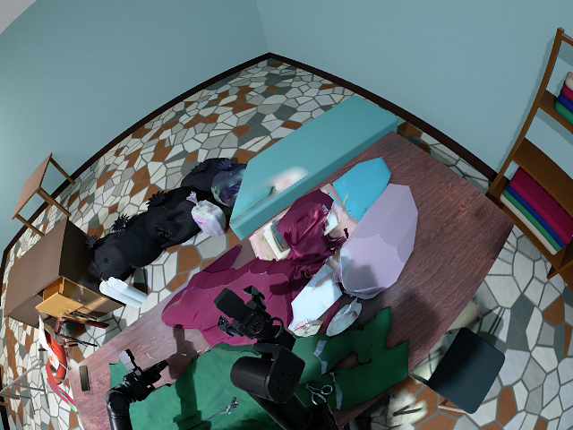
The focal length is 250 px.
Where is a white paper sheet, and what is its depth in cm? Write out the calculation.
Pixel: (316, 297)
Edges: (290, 322), (332, 280)
Span in the image = √((332 - 290)² + (322 - 280)²) = 59 px
Actual span ≈ 21.7 cm
Depth = focal length · actual span / span in the image = 250 · 21.7 / 59 = 91.9 cm
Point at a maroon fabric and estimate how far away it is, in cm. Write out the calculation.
Pixel: (305, 212)
Edges: (280, 219), (326, 261)
Span in the image = √((326 - 280)² + (261 - 219)²) = 62 px
Actual span ≈ 26.6 cm
Depth = focal length · actual span / span in the image = 250 · 26.6 / 62 = 107.3 cm
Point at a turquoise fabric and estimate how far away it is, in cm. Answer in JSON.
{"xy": [357, 182], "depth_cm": 112.6}
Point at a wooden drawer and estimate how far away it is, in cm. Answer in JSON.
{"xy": [64, 303], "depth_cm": 118.1}
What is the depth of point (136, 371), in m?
0.634
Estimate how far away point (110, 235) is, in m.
1.739
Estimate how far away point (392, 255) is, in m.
0.846
